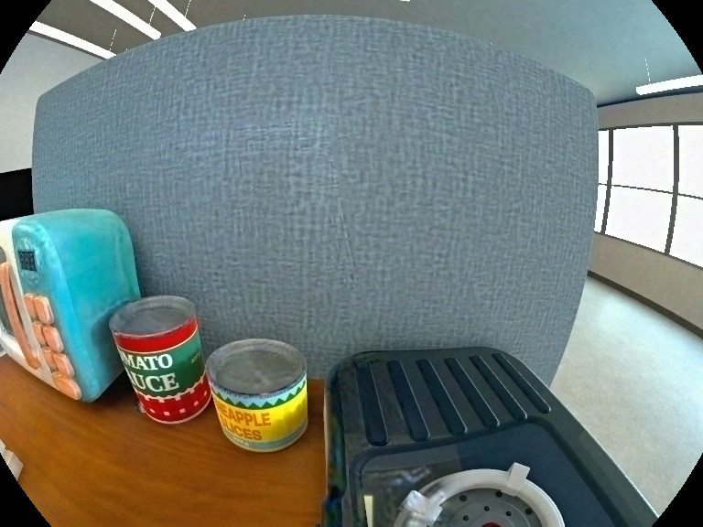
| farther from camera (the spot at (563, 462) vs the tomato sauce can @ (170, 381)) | tomato sauce can @ (170, 381) |
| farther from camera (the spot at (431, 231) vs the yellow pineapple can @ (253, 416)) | spot at (431, 231) |
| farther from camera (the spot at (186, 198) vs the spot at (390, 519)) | spot at (186, 198) |
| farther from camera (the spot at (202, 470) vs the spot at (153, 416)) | spot at (153, 416) |
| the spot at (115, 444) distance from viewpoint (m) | 0.113 |
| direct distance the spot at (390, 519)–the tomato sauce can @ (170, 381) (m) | 0.157 |
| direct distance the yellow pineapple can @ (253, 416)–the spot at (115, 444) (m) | 0.120 |
